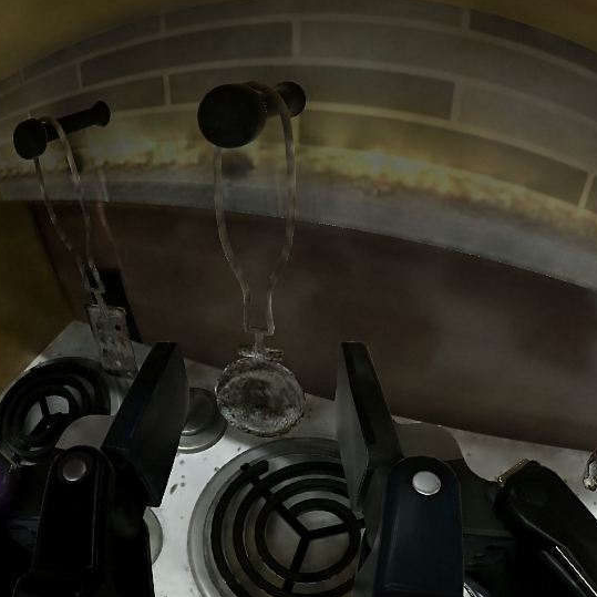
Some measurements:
From the hanging round utensil at (251,408) to point (199,356) it is 0.110 m.
The depth of the hanging slotted utensil at (110,312) is 0.166 m.
From the viewpoint of this photo, point (465,444) is 0.209 m away.
Measured from the camera, the hanging round utensil at (251,408) is 0.165 m away.
The distance between the lens and point (204,269) is 0.204 m.
Of the two, point (495,150) and point (462,349), the farther is point (462,349).
